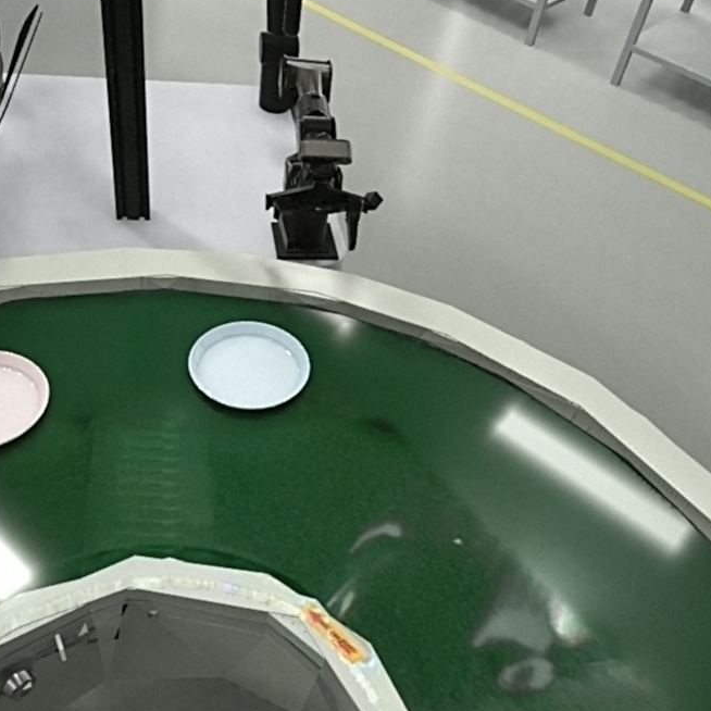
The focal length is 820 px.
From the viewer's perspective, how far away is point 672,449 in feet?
3.97

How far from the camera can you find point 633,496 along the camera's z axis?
3.884 ft

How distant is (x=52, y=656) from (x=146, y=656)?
5.25 inches

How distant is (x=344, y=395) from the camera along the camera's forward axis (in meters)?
1.24

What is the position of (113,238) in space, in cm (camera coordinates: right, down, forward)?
(-42.1, -20.4, 143.4)

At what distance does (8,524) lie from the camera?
3.315ft

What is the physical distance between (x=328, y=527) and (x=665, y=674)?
449mm

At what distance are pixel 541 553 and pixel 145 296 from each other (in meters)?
0.73

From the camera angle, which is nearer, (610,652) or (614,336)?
(610,652)

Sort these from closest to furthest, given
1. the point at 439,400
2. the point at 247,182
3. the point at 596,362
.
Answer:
the point at 439,400, the point at 247,182, the point at 596,362

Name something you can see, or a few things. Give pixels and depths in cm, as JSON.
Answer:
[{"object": "light blue plate", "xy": [246, 365], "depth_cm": 125.1}]

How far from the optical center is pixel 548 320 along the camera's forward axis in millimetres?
2715

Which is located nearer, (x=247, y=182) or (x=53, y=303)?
(x=53, y=303)

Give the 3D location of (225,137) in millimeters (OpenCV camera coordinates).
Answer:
(-272, -456, 1725)

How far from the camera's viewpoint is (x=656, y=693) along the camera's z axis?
975 mm

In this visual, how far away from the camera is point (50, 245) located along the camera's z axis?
1.40m

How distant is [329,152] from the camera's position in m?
1.24

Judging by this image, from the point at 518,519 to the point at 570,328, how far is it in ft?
5.50
